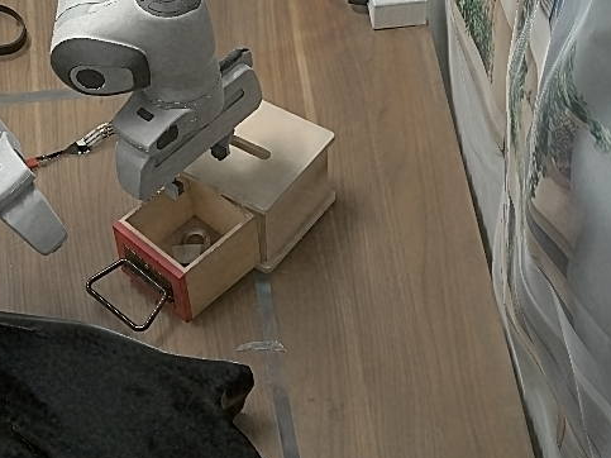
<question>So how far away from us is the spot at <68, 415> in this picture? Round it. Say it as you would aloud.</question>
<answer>two hundred sixty-eight centimetres</answer>
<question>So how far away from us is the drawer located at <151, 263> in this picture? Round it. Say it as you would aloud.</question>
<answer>two hundred ninety-two centimetres</answer>
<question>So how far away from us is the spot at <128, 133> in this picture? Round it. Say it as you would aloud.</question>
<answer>two hundred seventy-eight centimetres</answer>
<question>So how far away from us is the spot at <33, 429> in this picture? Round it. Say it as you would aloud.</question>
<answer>two hundred sixty-six centimetres</answer>
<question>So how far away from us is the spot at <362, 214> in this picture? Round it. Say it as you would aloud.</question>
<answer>three hundred six centimetres</answer>
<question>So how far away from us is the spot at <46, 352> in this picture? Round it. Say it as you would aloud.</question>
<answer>two hundred seventy-one centimetres</answer>
